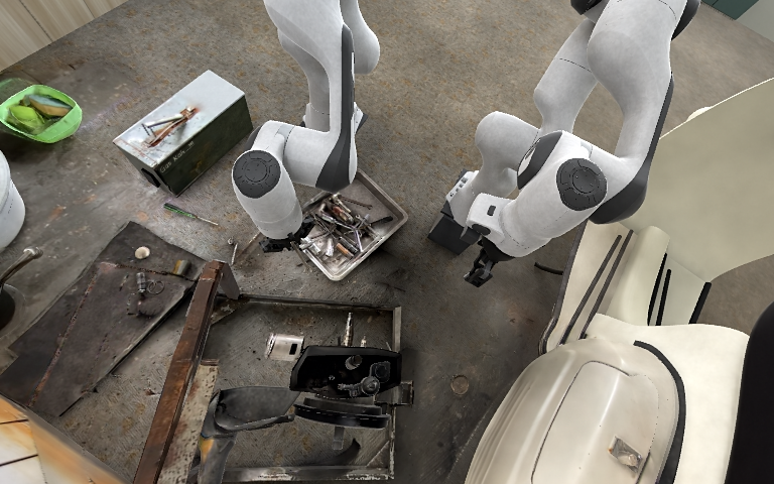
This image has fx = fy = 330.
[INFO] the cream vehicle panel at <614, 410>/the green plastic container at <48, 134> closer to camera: the cream vehicle panel
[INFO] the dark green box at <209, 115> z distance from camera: 110.1 cm
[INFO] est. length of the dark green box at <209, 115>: 42.2 cm
